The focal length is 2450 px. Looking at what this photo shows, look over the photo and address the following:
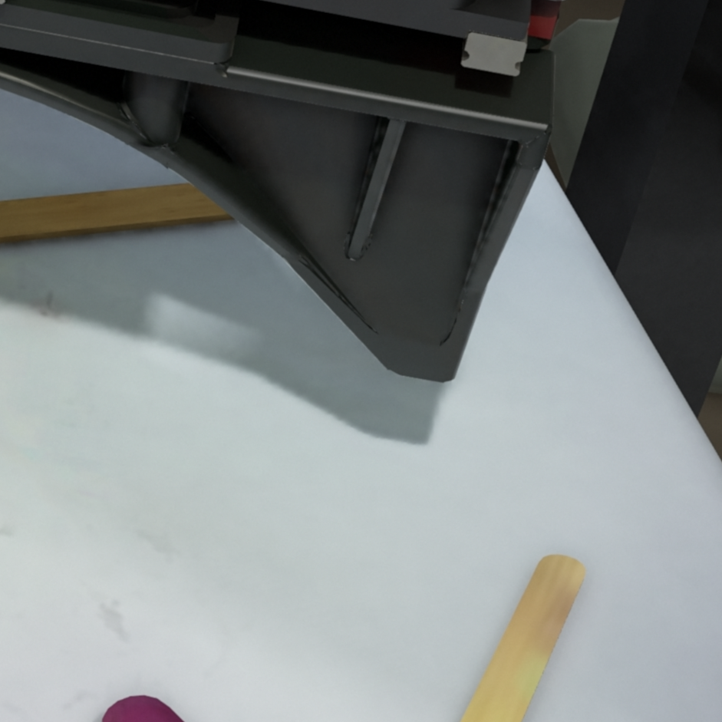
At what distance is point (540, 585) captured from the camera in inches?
18.40

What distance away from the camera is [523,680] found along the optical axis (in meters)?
0.450

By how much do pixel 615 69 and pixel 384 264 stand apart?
408 millimetres

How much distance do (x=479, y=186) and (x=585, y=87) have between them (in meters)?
0.657

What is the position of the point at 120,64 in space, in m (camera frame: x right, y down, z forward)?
(-0.037, -0.046, 0.378)

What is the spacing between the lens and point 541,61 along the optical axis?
39.2cm

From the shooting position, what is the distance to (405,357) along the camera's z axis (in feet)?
1.456

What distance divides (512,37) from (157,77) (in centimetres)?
5.7

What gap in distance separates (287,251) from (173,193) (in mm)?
110

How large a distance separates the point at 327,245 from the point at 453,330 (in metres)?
0.029

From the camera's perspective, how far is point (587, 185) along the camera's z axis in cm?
84.7

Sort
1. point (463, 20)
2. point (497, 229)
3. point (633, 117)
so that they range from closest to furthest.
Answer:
point (463, 20) → point (497, 229) → point (633, 117)

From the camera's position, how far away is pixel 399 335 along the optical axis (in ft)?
1.441

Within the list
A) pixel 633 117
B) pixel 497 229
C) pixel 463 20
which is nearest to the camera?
pixel 463 20

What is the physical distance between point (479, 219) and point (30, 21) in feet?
0.289

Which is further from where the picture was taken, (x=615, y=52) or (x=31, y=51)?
(x=615, y=52)

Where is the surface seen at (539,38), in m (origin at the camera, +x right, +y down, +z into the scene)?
(0.029, -0.051, 0.392)

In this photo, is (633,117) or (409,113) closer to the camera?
(409,113)

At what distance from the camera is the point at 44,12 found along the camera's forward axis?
1.216 ft

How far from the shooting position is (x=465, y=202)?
0.415 m

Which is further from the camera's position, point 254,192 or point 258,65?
point 254,192

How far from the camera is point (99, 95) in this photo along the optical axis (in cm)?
39.2

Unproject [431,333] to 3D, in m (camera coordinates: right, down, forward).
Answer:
(0.013, -0.005, 0.438)
